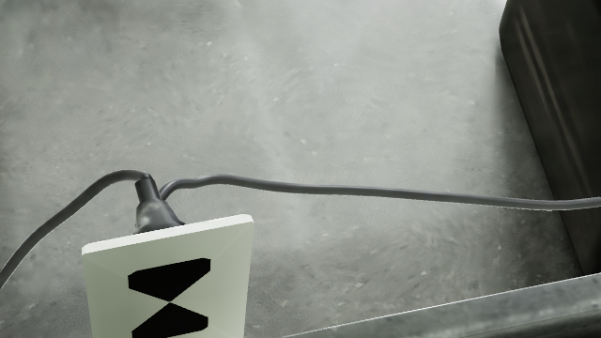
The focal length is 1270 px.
Query: Depth of the spot at pixel <202, 172> from the viewer? Reply in plain English.
Result: The spot at pixel <202, 172> sits 82.0 centimeters from the camera.
Query: Tell me how far into the scene the spot at pixel <277, 231> sits, measured from the camera. Reply in plain English.
Result: From the lens, the spot at pixel <277, 231> is about 80.0 centimeters away.
Query: From the camera, how far is the spot at pixel <14, 115>? Reply in plain English.
Result: The range from the camera to the spot at pixel <14, 115> is 83.2 centimeters.
Query: Could you tell me how far apart the spot at pixel <223, 308> and the spot at pixel <481, 108> really are? Reply in plain English.
Result: The spot at pixel <223, 308> and the spot at pixel <481, 108> are 36.1 centimeters apart.
Query: closer one? the spot at pixel <223, 308> / the spot at pixel <138, 115>
Reply in plain English.
Result: In the depth comparison of the spot at pixel <223, 308> and the spot at pixel <138, 115>, the closer one is the spot at pixel <223, 308>.
Query: Let me know the depth of the spot at pixel <165, 177>. Reply in plain English.
Result: From the lens, the spot at pixel <165, 177> is about 81.6 centimeters away.
Query: What's the distance between the spot at pixel <165, 177> and the spot at pixel <14, 115>? Reply in plain English.
Result: The distance of the spot at pixel <165, 177> from the spot at pixel <14, 115> is about 11.0 centimeters.
Query: Could you work out the distance between the spot at pixel <277, 231> and the spot at pixel <202, 172>? Reply in plain English.
Result: The vector from the spot at pixel <277, 231> to the spot at pixel <202, 172> has a length of 6.4 centimeters.
